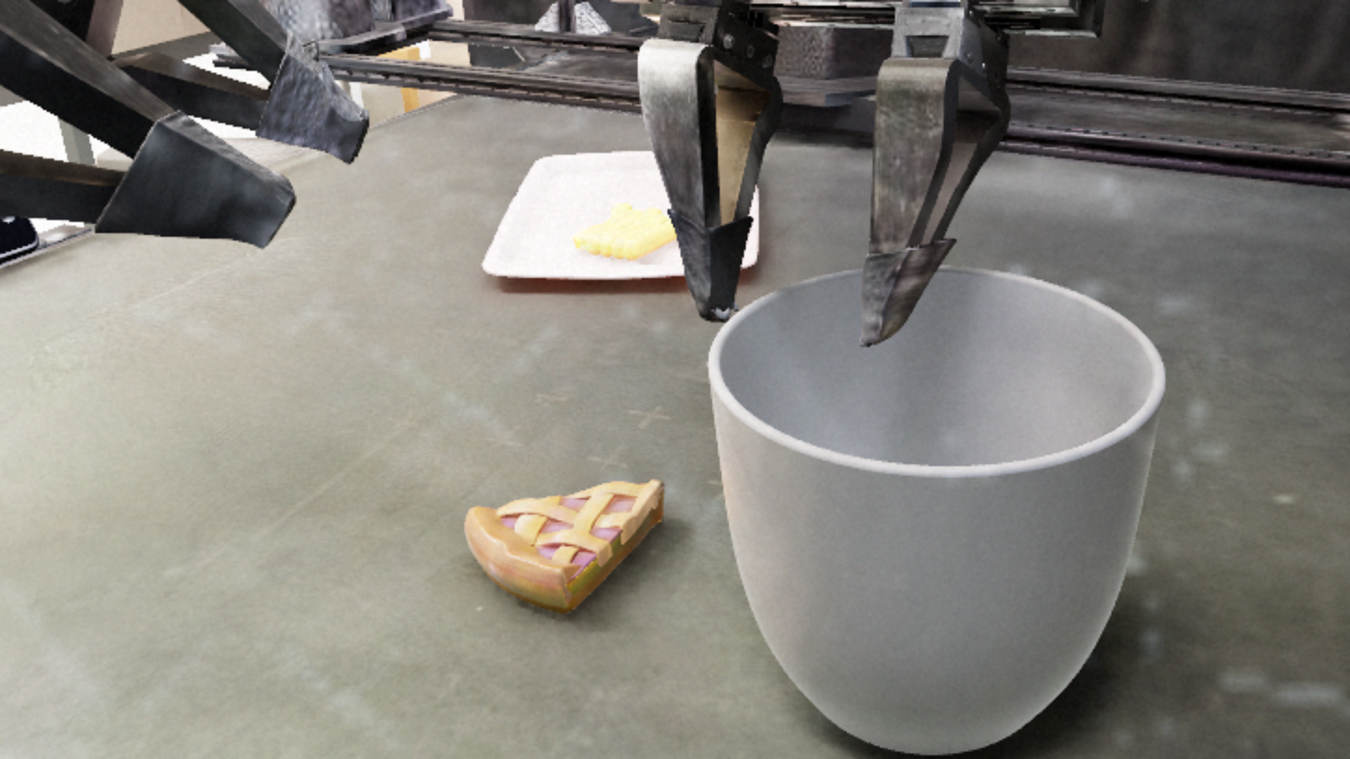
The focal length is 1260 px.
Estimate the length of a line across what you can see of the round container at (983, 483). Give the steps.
Actual span ≈ 10.9 cm
Edge pixels: (729, 519), (1142, 501)
Apparent span = √((1142 − 729)² + (519 − 501)²) = 413 px
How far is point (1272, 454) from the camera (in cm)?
51.4
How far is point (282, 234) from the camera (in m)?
0.749
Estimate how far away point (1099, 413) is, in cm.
38.1
